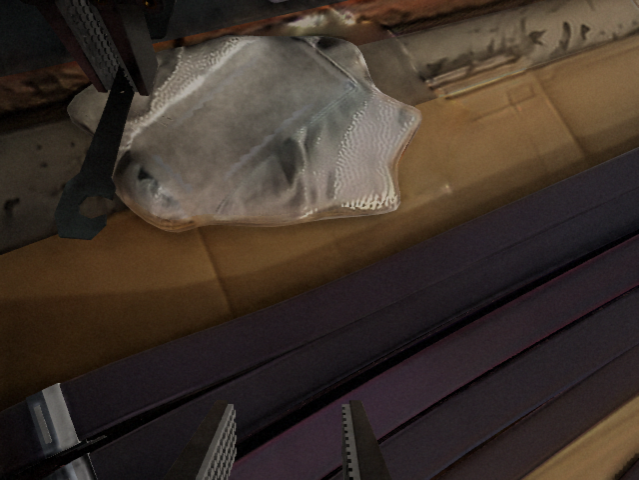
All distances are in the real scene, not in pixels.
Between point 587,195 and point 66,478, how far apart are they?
1.426 feet

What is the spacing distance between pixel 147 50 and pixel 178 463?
196 mm

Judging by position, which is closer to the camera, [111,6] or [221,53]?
[111,6]

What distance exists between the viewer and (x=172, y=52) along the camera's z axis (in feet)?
1.150

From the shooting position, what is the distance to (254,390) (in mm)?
289

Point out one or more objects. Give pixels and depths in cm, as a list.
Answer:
- crumpled white sheet (266, 119): 35.5 cm
- flat grey strip (78, 188): 21.1 cm

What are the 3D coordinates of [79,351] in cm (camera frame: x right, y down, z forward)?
(-17.6, 8.2, 32.3)

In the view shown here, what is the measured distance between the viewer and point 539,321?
335mm

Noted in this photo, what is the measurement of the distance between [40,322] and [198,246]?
125 mm

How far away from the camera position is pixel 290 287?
1.174 ft

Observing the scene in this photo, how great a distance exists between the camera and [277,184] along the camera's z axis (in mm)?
337

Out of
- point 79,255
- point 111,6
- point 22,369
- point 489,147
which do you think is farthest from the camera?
point 489,147

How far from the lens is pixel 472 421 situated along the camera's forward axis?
11.92 inches

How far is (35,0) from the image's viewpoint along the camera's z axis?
0.596ft

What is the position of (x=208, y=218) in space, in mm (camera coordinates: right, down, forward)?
(-86, -17, 341)

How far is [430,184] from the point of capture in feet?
1.322

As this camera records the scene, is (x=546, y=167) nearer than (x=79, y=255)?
No

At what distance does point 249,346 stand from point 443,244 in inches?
6.76
